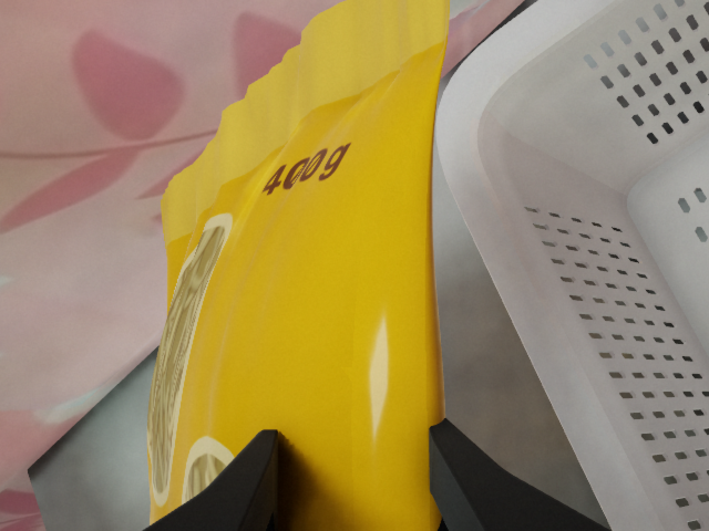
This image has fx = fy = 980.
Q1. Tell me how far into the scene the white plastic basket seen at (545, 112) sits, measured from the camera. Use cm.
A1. 35.5 cm

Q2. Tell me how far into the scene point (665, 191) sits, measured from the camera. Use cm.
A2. 40.1 cm

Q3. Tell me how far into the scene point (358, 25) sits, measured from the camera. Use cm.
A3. 19.2 cm

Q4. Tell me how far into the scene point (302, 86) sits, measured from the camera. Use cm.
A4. 20.7 cm

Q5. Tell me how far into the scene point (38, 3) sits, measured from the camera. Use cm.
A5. 29.9 cm

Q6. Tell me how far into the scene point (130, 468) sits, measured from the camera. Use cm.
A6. 55.5 cm

